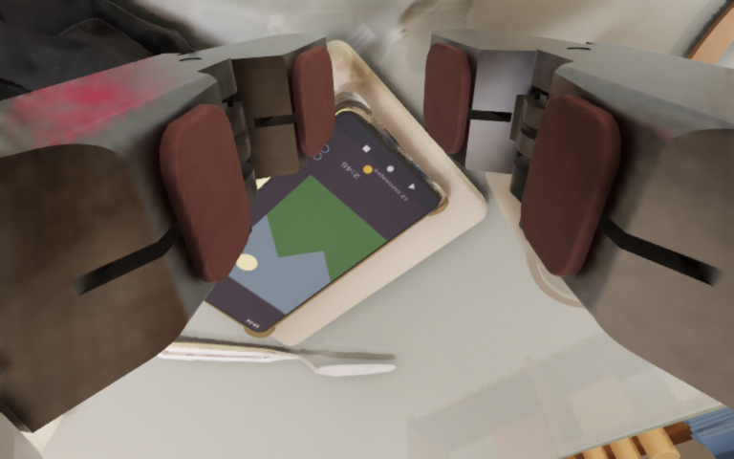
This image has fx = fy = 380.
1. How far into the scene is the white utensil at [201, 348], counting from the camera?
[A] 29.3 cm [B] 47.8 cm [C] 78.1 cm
A
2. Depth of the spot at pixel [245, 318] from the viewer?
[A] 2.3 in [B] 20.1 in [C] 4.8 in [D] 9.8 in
D
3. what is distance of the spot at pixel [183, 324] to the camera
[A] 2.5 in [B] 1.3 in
A
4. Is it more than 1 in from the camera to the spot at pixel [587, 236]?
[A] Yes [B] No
A
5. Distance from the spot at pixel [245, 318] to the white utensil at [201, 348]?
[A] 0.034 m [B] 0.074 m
B
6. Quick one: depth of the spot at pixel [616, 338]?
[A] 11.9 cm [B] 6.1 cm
B
